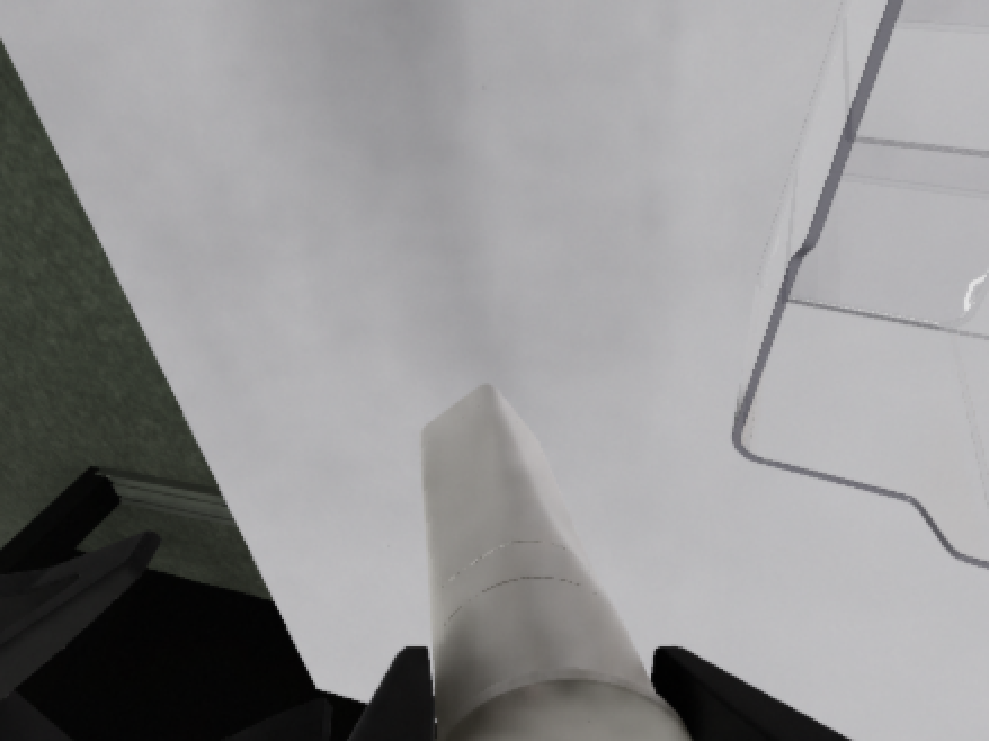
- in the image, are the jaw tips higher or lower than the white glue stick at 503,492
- lower
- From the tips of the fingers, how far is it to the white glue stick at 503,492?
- 1.2 in
